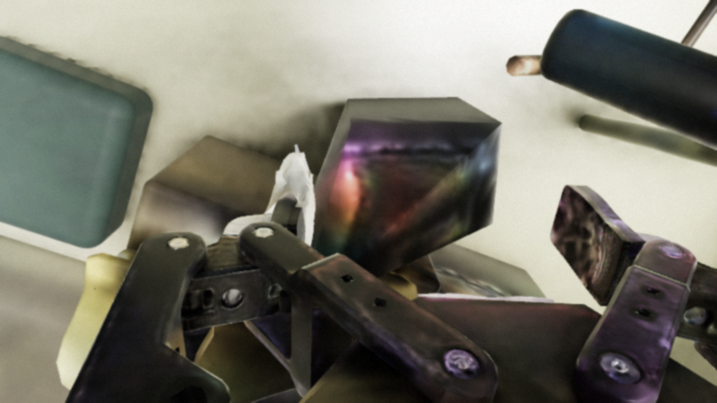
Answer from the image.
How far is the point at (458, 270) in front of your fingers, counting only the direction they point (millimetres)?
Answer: 47 mm
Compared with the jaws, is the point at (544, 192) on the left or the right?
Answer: right
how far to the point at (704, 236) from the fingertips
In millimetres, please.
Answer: 231 mm
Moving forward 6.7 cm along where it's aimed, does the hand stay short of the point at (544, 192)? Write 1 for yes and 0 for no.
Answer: 1
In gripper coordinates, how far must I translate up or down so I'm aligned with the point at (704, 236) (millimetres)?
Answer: down: 84 mm
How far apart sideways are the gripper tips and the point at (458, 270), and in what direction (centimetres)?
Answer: right: 3.0 cm
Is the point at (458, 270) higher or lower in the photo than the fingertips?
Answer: lower
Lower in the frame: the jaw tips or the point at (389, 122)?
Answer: the jaw tips
